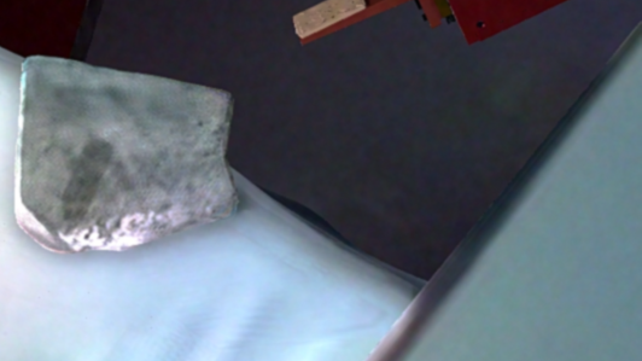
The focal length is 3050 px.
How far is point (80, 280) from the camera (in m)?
1.69
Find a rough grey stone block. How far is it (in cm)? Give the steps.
Position in the image: (144, 157)
Edge pixels: (15, 153), (227, 159)
Apparent size = sqrt((227 - 15)**2 + (159 - 153)**2) = 212 px
True size ~ 11.8 cm
Depth = focal length * true size / apparent size = 3050 * 11.8 / 212 = 169.8 cm
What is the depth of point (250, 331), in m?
1.68
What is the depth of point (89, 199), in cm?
168.3
